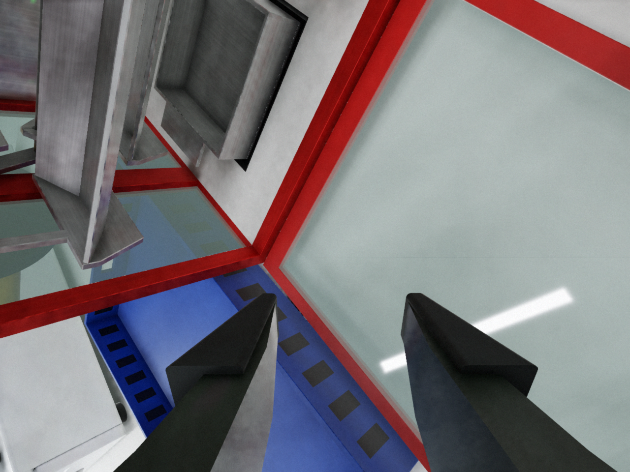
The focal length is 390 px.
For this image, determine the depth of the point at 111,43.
12.1 cm
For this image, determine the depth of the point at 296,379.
19.1 cm
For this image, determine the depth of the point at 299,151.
17.7 cm
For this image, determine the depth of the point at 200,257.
18.7 cm
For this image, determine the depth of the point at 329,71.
15.9 cm
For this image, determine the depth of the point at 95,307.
15.0 cm
